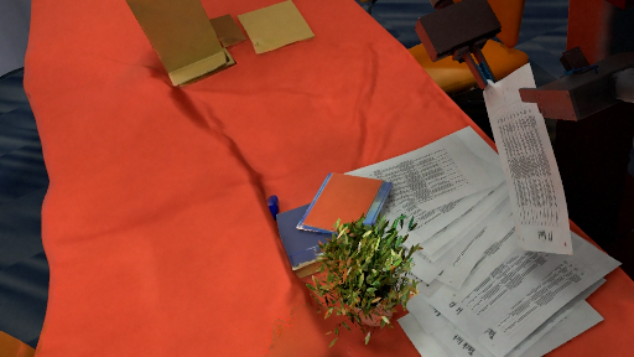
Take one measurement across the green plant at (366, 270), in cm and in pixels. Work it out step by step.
Actual span: about 20.8 cm
Edges: (352, 322), (382, 217)
Apparent span = sqrt((382 - 352)^2 + (322 - 217)^2) = 109 px
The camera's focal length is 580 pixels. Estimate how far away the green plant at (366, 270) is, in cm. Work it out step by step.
Distance from the camera = focal length * actual span / apparent span = 580 * 20.8 / 109 = 110.7 cm
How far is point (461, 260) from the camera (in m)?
1.25
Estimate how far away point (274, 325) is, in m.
1.19
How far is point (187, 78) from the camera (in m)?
2.06
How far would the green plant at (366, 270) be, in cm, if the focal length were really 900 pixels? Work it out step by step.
Distance from the camera = focal length * actual span / apparent span = 900 * 20.8 / 109 = 171.7 cm
